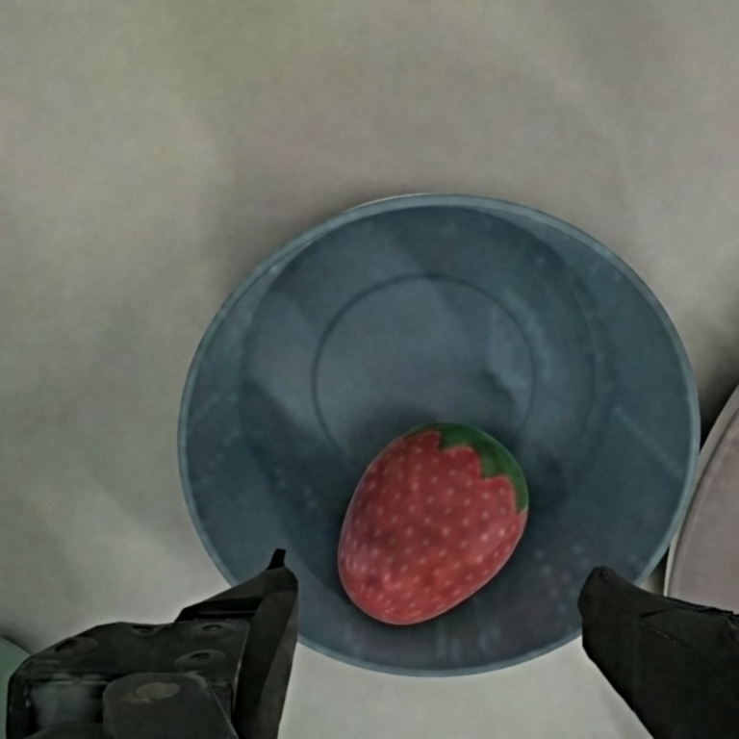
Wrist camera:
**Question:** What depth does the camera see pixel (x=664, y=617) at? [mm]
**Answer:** I'd estimate 120 mm.

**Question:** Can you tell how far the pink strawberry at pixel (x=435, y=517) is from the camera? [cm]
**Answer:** Somewhere near 18.0 cm.

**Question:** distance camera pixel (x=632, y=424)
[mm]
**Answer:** That's 193 mm.

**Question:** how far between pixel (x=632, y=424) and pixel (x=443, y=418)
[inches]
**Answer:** It comes to 2.0 in.

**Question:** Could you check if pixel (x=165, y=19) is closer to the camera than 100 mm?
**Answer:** no

